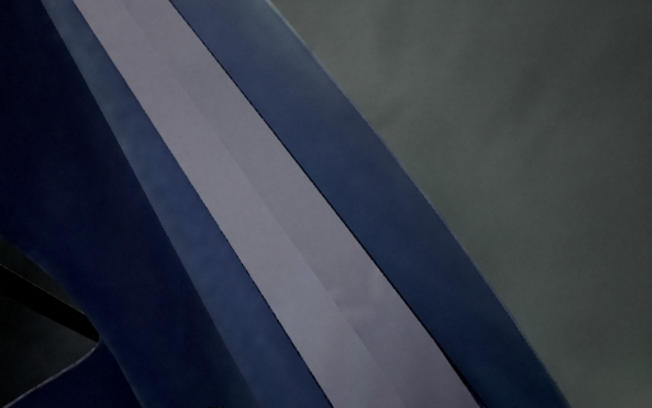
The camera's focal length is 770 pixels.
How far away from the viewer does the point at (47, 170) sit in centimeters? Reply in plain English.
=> The estimated depth of the point at (47, 170) from the camera is 24.0cm.
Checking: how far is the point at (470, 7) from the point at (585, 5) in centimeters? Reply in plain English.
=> As the crow flies, the point at (470, 7) to the point at (585, 5) is 15.7cm.
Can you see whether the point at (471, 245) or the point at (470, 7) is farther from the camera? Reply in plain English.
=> Of the point at (471, 245) and the point at (470, 7), the more remote from the camera is the point at (470, 7).
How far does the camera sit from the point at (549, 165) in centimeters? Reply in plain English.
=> From where the picture was taken, the point at (549, 165) is about 94.8cm away.
